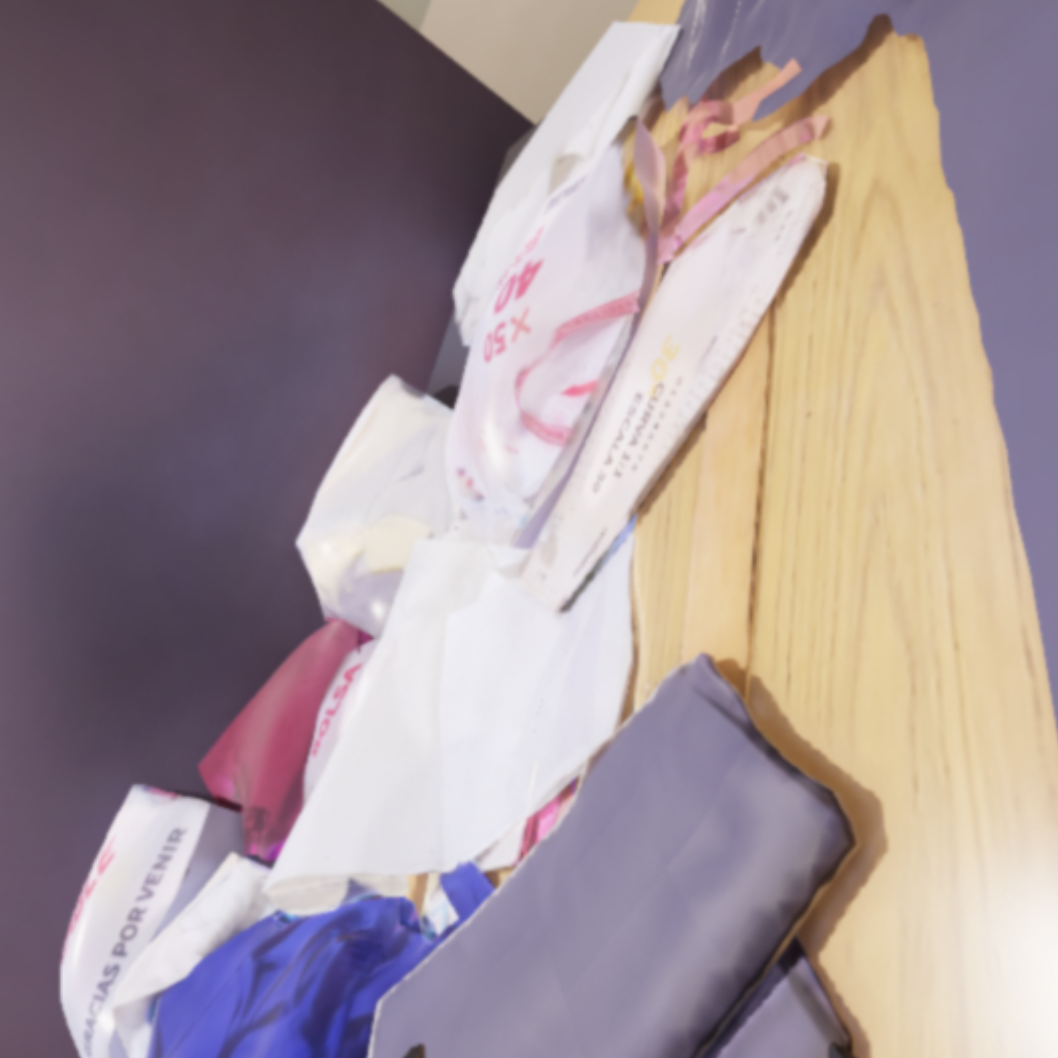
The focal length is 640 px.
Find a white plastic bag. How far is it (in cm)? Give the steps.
Location: (598, 226)
Edge pixels: (464, 529), (648, 131)
Size in the image = √((648 − 464)² + (529 − 131)²) = 438 px
Actual size ≈ 42.2 cm
Depth = focal length × actual size ÷ size in the image = 640 × 42.2 ÷ 438 = 61.7 cm
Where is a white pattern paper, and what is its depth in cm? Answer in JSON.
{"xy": [513, 664], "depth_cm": 51.3}
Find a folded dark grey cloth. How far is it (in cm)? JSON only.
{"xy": [592, 1020], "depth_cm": 26.9}
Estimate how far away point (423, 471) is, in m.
0.727
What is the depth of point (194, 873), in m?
0.562
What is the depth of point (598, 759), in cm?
35.3
